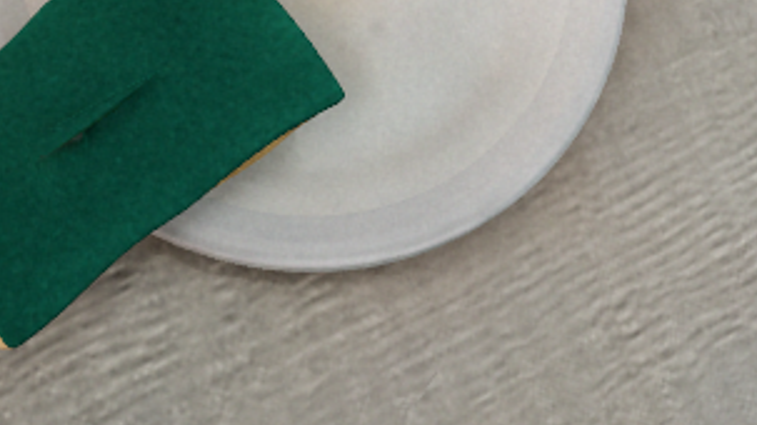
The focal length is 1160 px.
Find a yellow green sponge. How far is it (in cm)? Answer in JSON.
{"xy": [1, 148], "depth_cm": 24.8}
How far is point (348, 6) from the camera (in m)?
0.314
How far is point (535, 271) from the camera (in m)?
0.313
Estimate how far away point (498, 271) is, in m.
0.311
